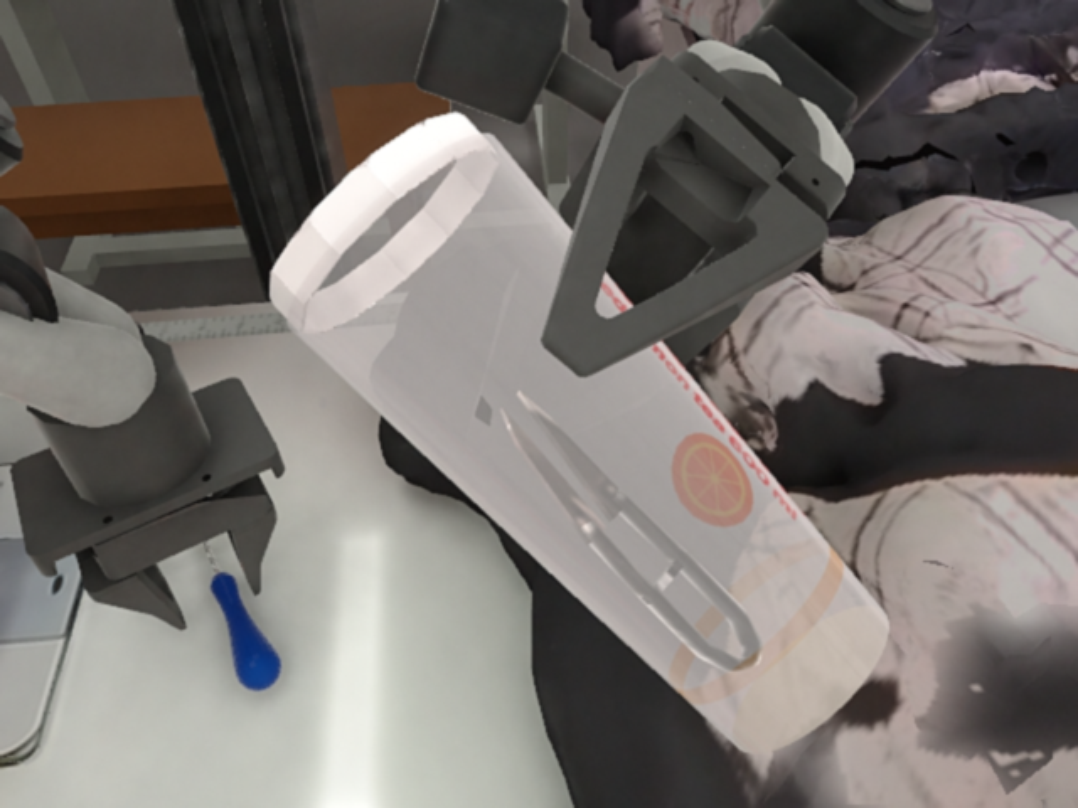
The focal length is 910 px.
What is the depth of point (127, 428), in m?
0.346
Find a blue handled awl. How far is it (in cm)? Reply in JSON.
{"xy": [261, 657], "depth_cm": 42.8}
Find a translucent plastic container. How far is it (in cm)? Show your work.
Pixel: (421, 255)
Edge pixels: (341, 181), (853, 694)
Size in pixels = sqrt((853 - 341)**2 + (694 - 181)**2) = 725 px
Real size ~ 18.4 cm
Depth = focal length * real size / size in pixels = 910 * 18.4 / 725 = 23.1 cm
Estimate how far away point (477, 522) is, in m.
0.502
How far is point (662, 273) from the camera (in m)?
0.328
